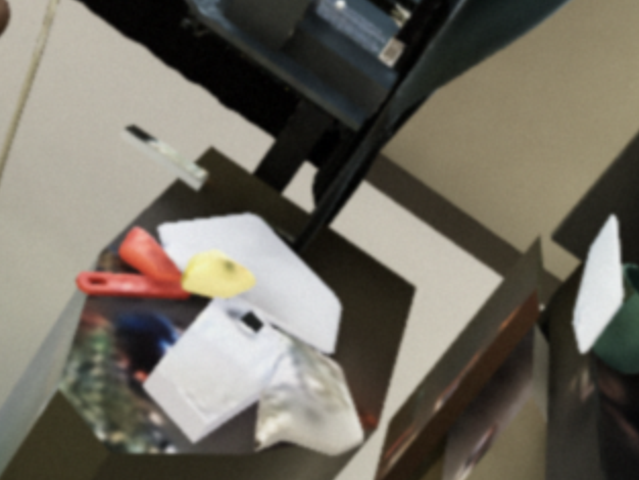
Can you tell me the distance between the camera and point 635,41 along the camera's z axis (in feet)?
8.302

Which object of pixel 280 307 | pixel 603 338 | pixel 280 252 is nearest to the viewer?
pixel 603 338

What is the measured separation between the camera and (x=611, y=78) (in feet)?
8.486

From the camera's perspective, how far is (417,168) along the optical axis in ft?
9.266

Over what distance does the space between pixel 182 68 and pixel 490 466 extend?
1368 millimetres

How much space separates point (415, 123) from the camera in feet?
9.084

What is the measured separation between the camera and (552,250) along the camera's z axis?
2835 millimetres

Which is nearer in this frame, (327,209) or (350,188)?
(327,209)

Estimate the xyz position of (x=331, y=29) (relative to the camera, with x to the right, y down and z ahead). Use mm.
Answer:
(12, -218, 981)

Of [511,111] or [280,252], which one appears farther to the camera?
[511,111]

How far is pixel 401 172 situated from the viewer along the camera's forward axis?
2.830 metres

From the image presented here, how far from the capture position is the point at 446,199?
9.327 feet

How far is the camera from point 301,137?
4.367 feet

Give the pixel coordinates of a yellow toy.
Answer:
[201, 268]

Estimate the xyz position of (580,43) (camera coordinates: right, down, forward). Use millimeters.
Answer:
(727, -547, 2567)

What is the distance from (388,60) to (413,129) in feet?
5.435

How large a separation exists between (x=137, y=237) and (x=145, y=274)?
42mm

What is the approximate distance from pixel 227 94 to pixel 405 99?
1.028 meters

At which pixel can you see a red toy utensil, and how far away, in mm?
(152,286), 1013 mm
